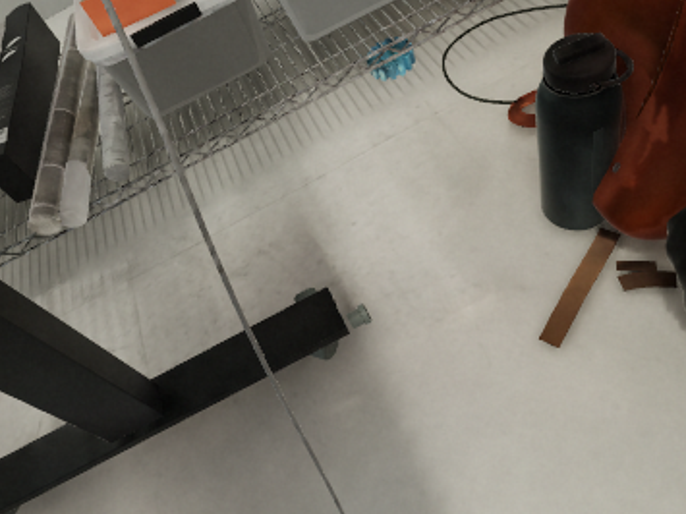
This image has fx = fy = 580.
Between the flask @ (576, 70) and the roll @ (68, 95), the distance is 89.9 centimetres.
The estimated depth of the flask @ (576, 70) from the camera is 60.4 centimetres.
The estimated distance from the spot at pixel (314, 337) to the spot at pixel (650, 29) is 51.2 centimetres.
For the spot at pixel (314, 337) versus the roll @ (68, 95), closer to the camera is the spot at pixel (314, 337).
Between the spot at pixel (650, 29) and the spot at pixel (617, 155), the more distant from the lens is the spot at pixel (617, 155).
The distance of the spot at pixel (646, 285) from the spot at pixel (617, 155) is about 16.7 centimetres.
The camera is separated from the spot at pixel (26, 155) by 96.5 centimetres.
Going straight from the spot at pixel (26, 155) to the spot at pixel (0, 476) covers 51.6 centimetres.
